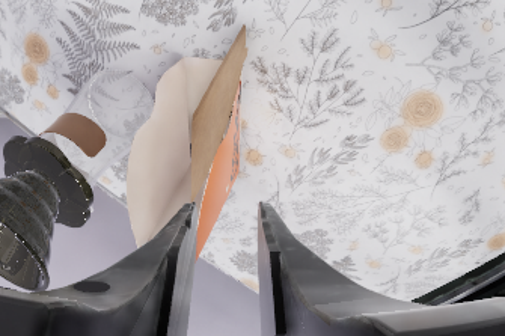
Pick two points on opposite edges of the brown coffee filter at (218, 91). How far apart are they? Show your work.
True span: about 13.0 cm
Endpoints: (191, 175), (239, 30)
Span in the image = sqrt((239 - 191)^2 + (175 - 30)^2) = 153 px
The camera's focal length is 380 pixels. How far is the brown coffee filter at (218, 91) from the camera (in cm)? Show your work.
Distance = focal length * true span / span in the image = 380 * 13.0 / 153 = 32.3 cm
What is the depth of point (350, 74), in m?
0.309
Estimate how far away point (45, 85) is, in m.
0.413
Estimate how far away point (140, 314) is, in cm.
6.6
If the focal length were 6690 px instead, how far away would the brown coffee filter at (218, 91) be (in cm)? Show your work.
Distance = focal length * true span / span in the image = 6690 * 13.0 / 153 = 568.4 cm
